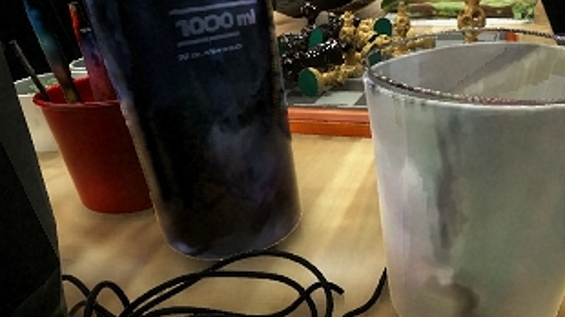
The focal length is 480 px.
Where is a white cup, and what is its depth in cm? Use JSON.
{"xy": [452, 172], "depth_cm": 16.3}
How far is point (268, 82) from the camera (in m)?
0.257
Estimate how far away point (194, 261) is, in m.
0.291
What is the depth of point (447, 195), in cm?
17.0
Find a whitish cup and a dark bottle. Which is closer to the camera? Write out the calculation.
Whitish cup: at (527, 77), depth ≈ 22.5 cm
Dark bottle: at (239, 175), depth ≈ 26.1 cm
Depths: 22.5 < 26.1
Closer: whitish cup
